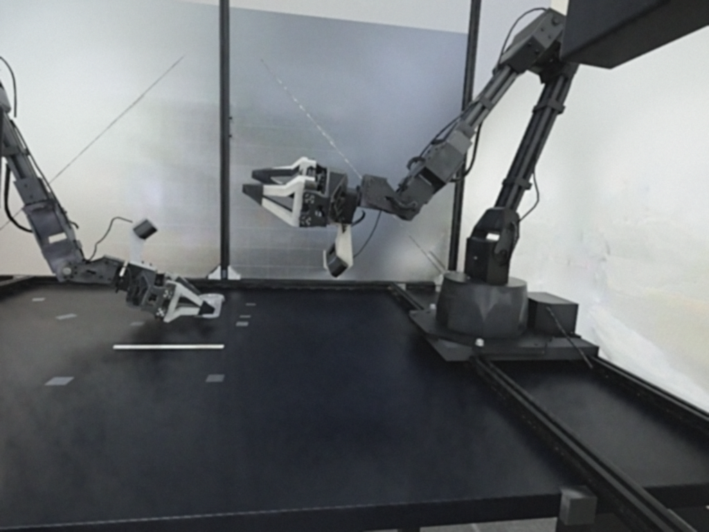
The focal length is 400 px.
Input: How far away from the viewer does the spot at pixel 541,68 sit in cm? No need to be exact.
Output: 59 cm
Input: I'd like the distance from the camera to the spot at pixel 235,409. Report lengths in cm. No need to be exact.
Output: 40 cm
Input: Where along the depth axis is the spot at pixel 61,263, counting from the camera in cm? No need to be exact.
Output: 59 cm
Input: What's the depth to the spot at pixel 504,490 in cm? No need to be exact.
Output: 30 cm
